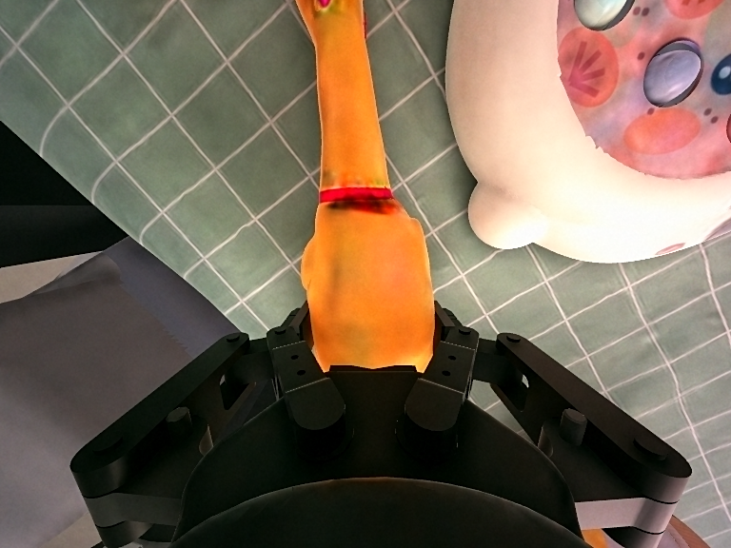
the surface at (493,107) distance from lens (inches):
4.6
the surface at (494,184) behind the surface at (310,410) (depth) (inches):
3.3
distance from camera to the surface at (56,403) (inches):
8.3
the surface at (380,206) z-depth (inches):
4.5
the surface at (495,420) or the surface at (677,137) in front:
surface at (495,420)
